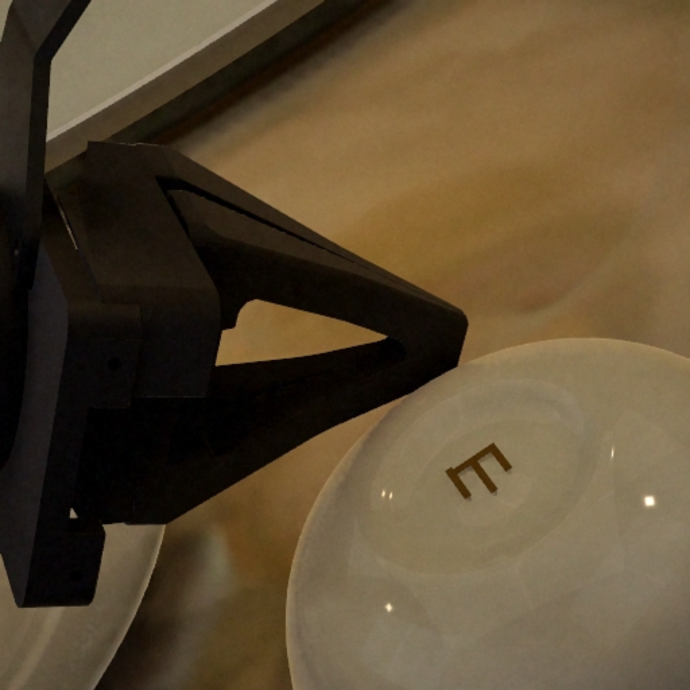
Q1. Looking at this photo, is the point at (x=557, y=3) farther from the camera than the point at (x=681, y=159)? Reply YES or NO.
A1. YES

Q2. Which one is farther, camera-wise: the point at (x=206, y=279) or the point at (x=550, y=263)?
A2. The point at (x=550, y=263) is more distant.

Q3. distance from camera to the point at (x=515, y=101) in mm?
A3. Around 534 millimetres.

Q4. From the camera's point of view, which is nearer: the point at (x=572, y=240) or the point at (x=120, y=429)?
A4. The point at (x=120, y=429), it seems.

Q5. Estimate the real-world distance between the point at (x=120, y=429) and the point at (x=550, y=263). [mm]
A5. roughly 144 millimetres

Q6. What is the true 3D distance from the point at (x=572, y=240) to the point at (x=515, y=101) in mm?
A6. Estimated: 68 millimetres.

